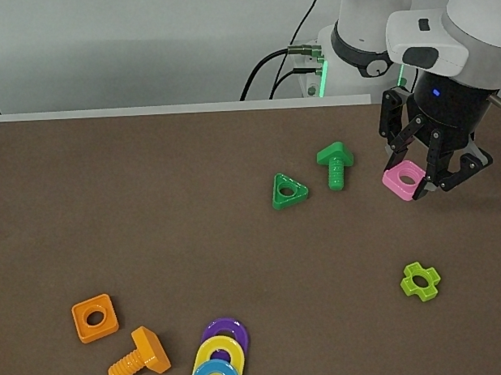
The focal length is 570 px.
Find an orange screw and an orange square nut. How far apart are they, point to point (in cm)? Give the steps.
Orange screw: pixel (117, 372), depth ≈ 60.6 cm
Orange square nut: pixel (110, 317), depth ≈ 65.4 cm
Gap across the image ≈ 4.7 cm
Depth gap = 65.4 − 60.6 = 4.8 cm
Distance = √(gap across the image² + depth gap²) = √(4.7² + 4.8²) = 6.7 cm
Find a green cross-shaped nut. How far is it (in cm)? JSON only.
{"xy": [410, 271], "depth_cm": 69.1}
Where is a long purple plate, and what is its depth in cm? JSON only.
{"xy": [227, 322], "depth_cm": 65.8}
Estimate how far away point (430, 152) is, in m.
0.62
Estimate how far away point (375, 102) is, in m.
1.02
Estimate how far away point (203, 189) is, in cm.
78.4
